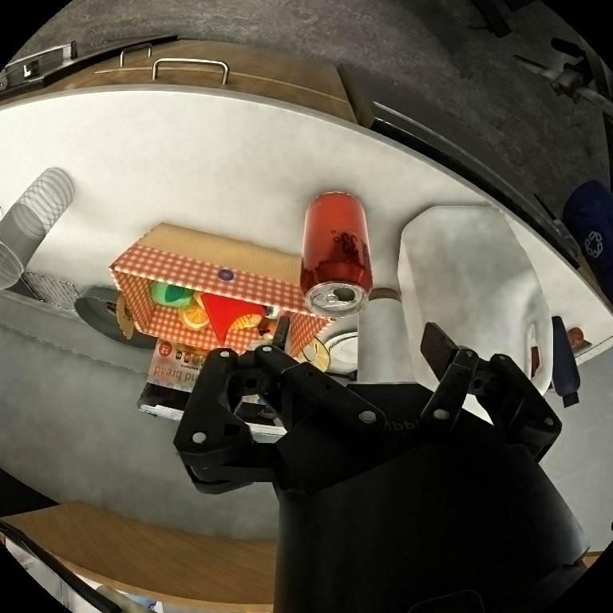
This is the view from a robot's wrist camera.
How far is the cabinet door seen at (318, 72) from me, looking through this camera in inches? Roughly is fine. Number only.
18
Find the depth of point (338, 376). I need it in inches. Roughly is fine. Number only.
29
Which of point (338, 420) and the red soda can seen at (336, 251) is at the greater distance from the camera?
red soda can seen at (336, 251)
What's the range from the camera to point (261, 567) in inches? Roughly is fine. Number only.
13
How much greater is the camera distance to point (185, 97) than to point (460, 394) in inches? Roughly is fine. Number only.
4
